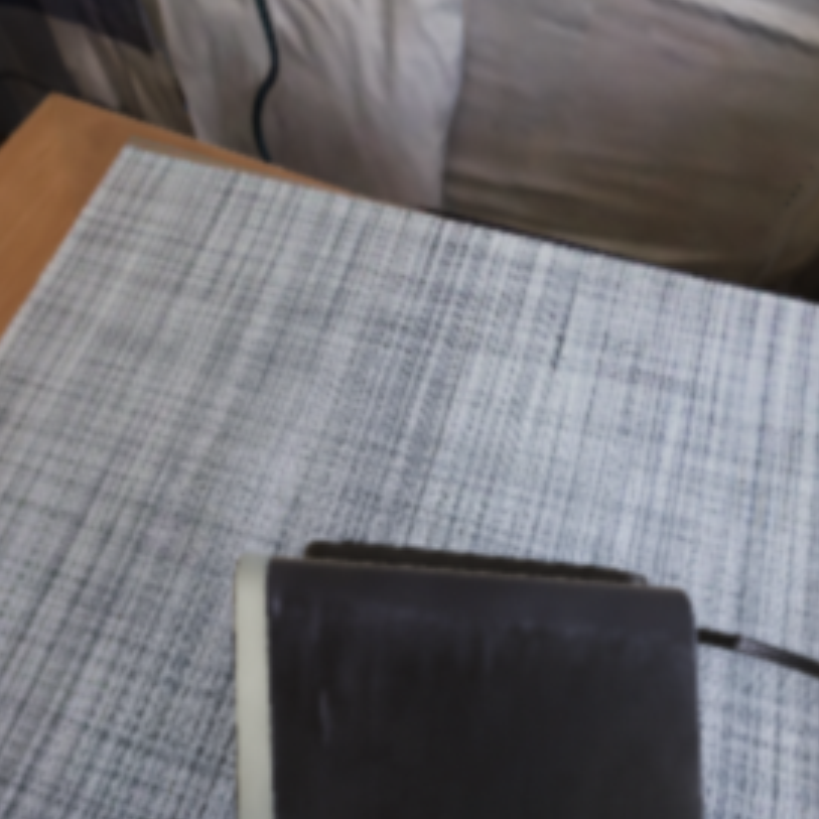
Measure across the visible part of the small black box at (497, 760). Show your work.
Real span ≈ 7.4 cm
Opposite edges: (235, 760), (700, 760)
Span in pixels = 700 - 235 = 465 px
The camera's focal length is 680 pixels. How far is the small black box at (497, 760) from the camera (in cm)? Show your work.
Depth = focal length × real span / span in pixels = 680 × 7.4 / 465 = 10.8 cm
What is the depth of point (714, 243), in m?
0.52
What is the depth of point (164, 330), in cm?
26.2
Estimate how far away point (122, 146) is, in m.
0.30
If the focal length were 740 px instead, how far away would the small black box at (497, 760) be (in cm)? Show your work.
Depth = focal length × real span / span in pixels = 740 × 7.4 / 465 = 11.8 cm
